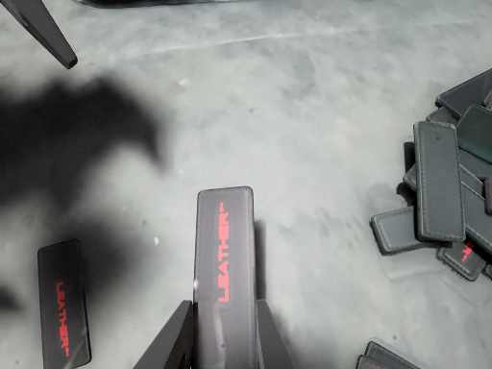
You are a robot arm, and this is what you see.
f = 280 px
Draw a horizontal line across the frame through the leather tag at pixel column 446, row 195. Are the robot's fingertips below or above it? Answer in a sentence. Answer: In the frame, the robot's fingertips are below the leather tag at pixel column 446, row 195.
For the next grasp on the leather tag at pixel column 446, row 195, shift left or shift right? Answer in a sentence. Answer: Horizontally, the leather tag at pixel column 446, row 195 is offset from the gripper to the right.
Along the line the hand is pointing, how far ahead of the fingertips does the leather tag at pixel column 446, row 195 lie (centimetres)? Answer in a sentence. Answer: The forward offset of the leather tag at pixel column 446, row 195 from the gripper's fingertips along the approach axis is 5.7 cm.
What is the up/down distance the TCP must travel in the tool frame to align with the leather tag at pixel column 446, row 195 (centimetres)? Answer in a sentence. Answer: In the eye-in-hand camera, the up/down gap between the gripper's aim and the leather tag at pixel column 446, row 195 is 1.3 cm up.
